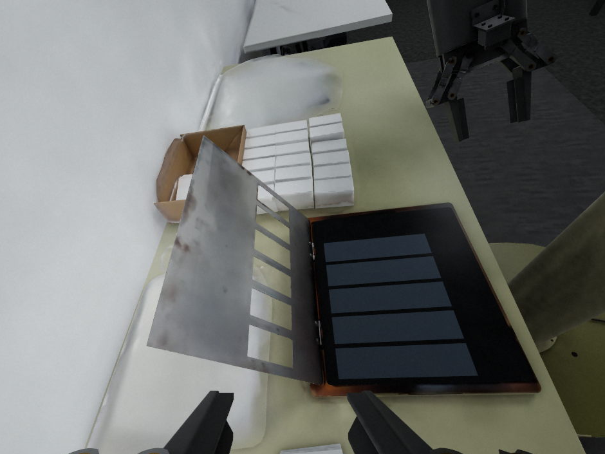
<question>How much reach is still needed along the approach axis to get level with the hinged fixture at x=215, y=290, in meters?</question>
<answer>About 0.151 m.</answer>
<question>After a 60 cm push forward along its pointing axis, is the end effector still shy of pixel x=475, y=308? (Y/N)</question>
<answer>N.</answer>
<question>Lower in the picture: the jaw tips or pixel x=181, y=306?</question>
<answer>The jaw tips.</answer>
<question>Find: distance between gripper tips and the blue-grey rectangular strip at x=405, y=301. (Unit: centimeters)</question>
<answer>About 33.3 cm.</answer>
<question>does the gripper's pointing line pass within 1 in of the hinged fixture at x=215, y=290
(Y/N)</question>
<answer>N.</answer>
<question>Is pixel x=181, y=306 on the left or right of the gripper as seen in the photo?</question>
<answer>Left.</answer>
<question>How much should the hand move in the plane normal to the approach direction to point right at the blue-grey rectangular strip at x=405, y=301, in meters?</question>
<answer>Right by 0.186 m, up by 0.034 m.</answer>
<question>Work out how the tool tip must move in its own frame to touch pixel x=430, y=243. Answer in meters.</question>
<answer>Right by 0.250 m, up by 0.125 m, forward by 0.314 m.</answer>
